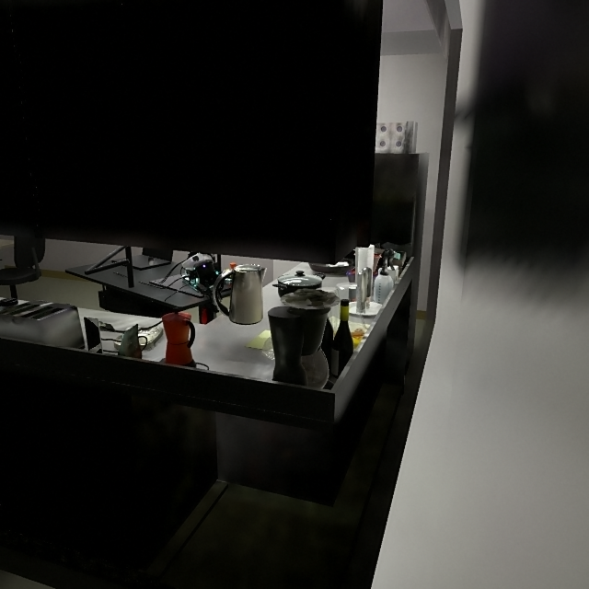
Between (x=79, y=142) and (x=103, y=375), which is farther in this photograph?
(x=103, y=375)

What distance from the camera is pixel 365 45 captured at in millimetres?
1523

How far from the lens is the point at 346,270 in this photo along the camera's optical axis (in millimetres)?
3379

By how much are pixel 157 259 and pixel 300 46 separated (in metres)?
2.453

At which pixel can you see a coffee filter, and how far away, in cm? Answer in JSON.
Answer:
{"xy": [303, 295], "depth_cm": 162.6}

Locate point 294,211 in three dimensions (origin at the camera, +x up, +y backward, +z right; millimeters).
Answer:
(232, -1433, 1)

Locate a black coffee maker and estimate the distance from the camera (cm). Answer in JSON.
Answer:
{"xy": [296, 324], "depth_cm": 156.3}

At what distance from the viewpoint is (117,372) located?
1.794 meters

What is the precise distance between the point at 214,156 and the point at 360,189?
47.6 cm

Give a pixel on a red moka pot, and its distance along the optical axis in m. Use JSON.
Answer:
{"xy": [182, 325], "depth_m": 1.804}

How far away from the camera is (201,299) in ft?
8.913

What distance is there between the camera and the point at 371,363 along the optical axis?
3.072 meters

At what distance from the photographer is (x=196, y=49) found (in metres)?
1.403

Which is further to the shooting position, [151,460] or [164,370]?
[151,460]

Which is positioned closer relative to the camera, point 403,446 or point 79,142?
point 79,142

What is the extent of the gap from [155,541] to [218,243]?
1309mm

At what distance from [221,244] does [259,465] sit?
135.9 cm

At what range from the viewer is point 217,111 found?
143.0 centimetres

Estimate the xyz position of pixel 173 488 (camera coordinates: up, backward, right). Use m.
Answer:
(-0.818, -2.167, -0.511)

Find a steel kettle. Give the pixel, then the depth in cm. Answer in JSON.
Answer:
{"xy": [245, 284], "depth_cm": 208.8}

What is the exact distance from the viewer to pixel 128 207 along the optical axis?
5.270 ft
